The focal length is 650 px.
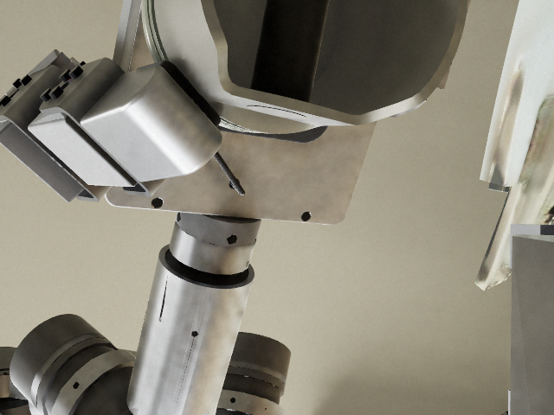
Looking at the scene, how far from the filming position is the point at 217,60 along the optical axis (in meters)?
0.138

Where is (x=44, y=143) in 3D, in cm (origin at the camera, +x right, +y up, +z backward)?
(-7.3, 2.0, -20.4)

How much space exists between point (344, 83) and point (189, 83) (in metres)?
0.049

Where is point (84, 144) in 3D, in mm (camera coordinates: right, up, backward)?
(-54, 17, -181)

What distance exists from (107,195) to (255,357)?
36.5 centimetres

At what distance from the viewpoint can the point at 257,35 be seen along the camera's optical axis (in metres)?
0.188

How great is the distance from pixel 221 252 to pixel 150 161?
0.485 ft

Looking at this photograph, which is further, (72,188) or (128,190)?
(72,188)

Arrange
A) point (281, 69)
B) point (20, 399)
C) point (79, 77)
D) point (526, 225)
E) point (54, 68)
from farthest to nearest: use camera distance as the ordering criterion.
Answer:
point (20, 399) → point (54, 68) → point (79, 77) → point (281, 69) → point (526, 225)

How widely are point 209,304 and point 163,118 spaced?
0.176 metres

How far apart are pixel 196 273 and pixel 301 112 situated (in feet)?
0.576

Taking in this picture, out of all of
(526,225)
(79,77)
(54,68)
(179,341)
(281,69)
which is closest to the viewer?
(526,225)

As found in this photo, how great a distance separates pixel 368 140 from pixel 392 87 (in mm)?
153

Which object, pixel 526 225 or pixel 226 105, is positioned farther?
pixel 226 105

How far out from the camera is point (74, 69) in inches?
7.13

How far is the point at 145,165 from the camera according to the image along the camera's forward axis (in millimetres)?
170

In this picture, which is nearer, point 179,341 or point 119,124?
point 119,124

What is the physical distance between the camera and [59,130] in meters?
0.184

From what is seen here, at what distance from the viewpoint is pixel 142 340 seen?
1.114ft

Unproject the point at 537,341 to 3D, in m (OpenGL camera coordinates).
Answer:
(0.020, -0.010, -0.050)

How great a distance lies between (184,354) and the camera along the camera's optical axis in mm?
325

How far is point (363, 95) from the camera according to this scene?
17.8cm

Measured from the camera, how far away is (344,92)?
187mm
